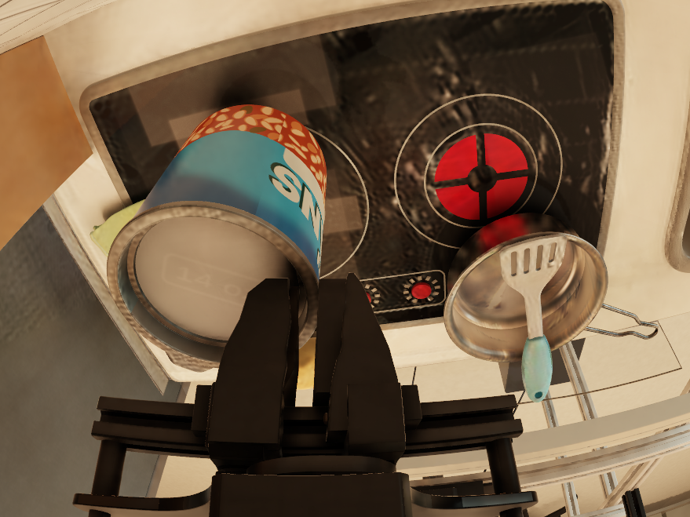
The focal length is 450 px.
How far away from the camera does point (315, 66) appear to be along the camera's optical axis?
188mm

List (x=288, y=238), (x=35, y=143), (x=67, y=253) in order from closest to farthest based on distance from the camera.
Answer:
(x=288, y=238) < (x=35, y=143) < (x=67, y=253)

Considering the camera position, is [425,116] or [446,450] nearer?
[446,450]

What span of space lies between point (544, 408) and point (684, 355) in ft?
3.475

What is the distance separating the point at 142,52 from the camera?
185 mm

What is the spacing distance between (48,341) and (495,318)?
336mm

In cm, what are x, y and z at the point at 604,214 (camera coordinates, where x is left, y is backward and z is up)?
(-15.1, -23.3, 2.4)

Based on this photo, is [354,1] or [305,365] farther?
[305,365]

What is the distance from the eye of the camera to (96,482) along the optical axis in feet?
0.264

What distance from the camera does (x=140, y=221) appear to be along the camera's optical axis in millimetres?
110

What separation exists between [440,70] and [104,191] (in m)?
0.196

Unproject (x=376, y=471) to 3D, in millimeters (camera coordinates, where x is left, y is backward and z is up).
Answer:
(-6, -78, -40)

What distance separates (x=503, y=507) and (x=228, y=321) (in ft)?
0.329

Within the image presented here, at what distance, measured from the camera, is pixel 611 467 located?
0.355 meters

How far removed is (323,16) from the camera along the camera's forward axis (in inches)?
6.94

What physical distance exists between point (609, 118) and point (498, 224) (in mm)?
83

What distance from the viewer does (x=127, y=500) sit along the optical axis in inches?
2.81

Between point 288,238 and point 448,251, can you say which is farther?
point 448,251

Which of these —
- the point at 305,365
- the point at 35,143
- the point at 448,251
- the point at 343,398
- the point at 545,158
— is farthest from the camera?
the point at 305,365

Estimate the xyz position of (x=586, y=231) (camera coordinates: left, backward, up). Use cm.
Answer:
(-14.3, -24.1, 1.5)

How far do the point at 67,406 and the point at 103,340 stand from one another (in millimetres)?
80

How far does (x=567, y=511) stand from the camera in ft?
2.268

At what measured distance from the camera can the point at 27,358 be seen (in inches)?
10.88
